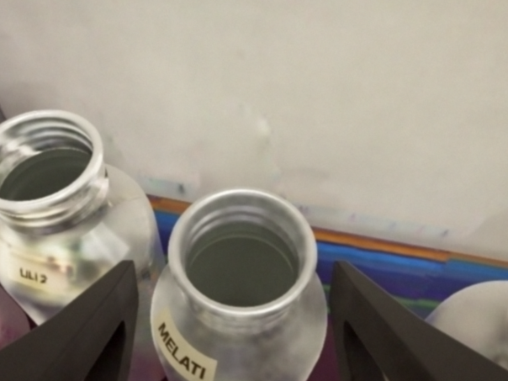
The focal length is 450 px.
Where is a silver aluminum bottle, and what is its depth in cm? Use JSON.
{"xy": [248, 341], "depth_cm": 11.1}
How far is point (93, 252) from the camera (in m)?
0.13
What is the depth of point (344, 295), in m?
0.10
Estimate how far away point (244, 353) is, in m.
0.11
